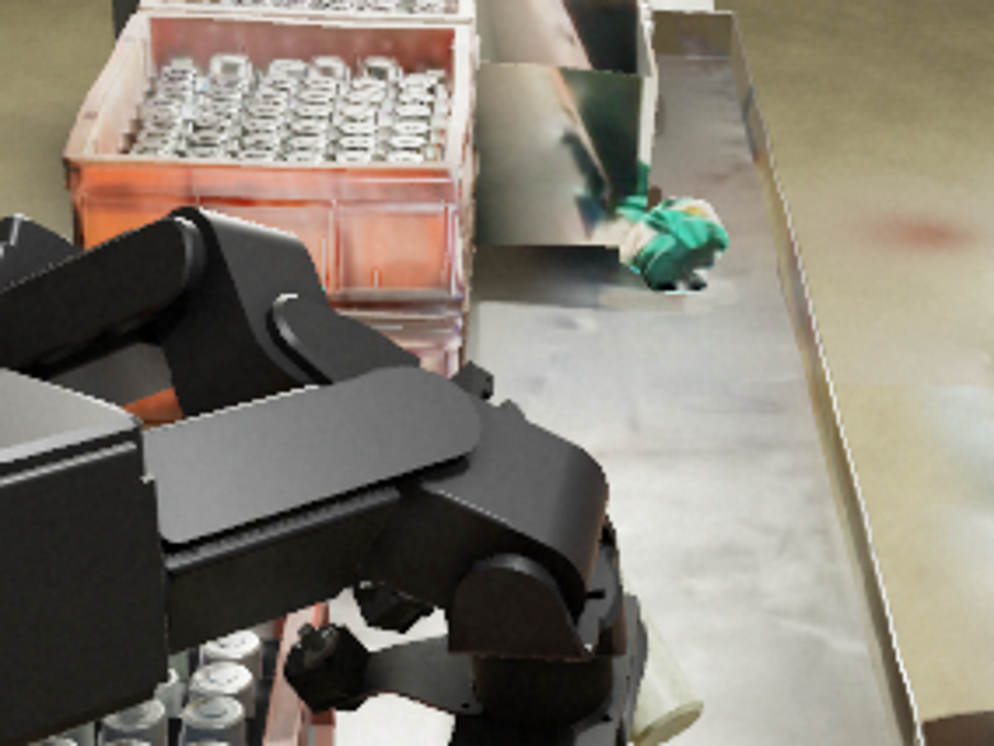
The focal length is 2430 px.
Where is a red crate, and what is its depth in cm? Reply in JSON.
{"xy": [400, 222], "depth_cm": 190.2}
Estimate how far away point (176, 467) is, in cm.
81.7
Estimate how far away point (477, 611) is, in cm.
90.9
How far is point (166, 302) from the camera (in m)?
1.10
